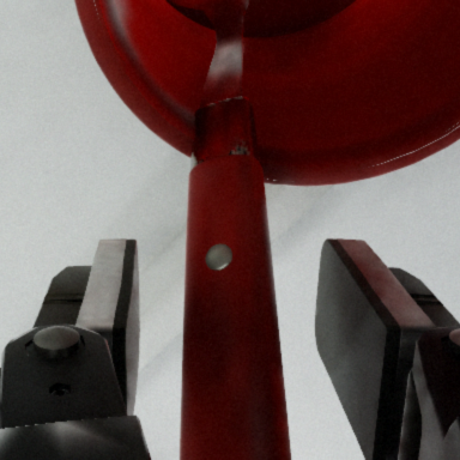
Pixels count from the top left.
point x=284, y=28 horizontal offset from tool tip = 2.4 cm right
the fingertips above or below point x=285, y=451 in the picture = above
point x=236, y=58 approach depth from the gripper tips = 3.4 cm
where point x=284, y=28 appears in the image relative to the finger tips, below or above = above
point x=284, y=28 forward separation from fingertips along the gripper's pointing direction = 9.5 cm
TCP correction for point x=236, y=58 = 0.4 cm right and 3.8 cm up
